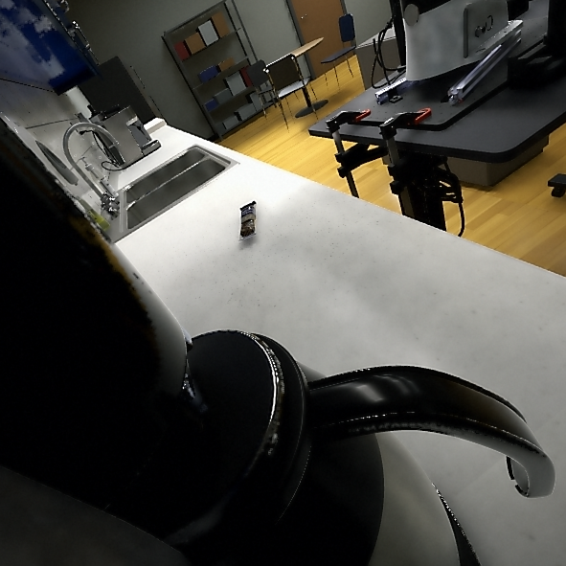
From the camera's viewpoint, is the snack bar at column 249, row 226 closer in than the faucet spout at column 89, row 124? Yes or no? yes
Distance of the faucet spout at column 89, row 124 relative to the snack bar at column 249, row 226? 1058 millimeters
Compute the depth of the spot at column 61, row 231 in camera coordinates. 67 millimeters
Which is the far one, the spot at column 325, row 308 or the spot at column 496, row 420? the spot at column 325, row 308
